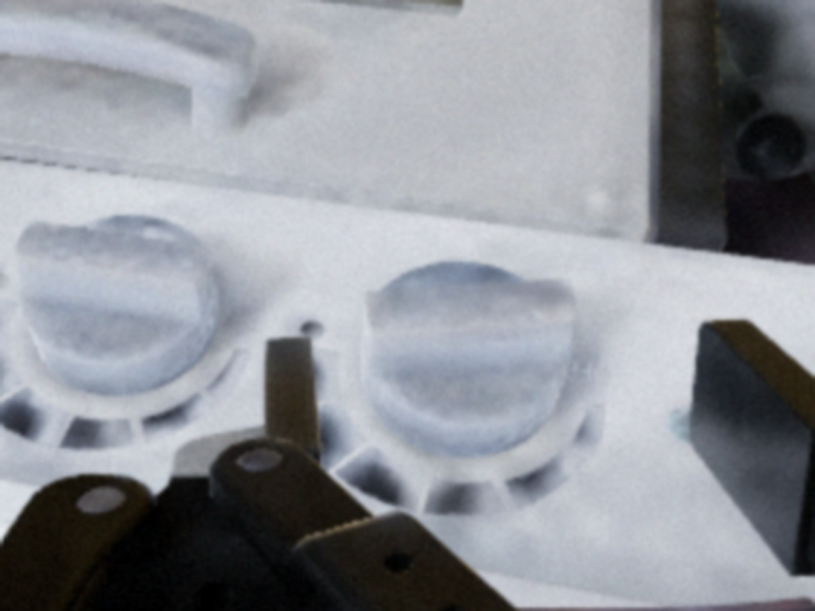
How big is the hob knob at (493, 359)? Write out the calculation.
Actual span ≈ 3.9 cm
Edge pixels: (360, 359), (569, 359)
Apparent span = 569 - 360 = 209 px
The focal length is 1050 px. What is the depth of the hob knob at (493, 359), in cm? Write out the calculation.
Depth = focal length · actual span / apparent span = 1050 · 3.9 / 209 = 19.6 cm
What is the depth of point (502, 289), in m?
0.19
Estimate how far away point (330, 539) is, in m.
0.10
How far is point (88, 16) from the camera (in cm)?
24.8
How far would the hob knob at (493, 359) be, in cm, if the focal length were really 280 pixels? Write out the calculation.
Depth = focal length · actual span / apparent span = 280 · 3.9 / 209 = 5.2 cm
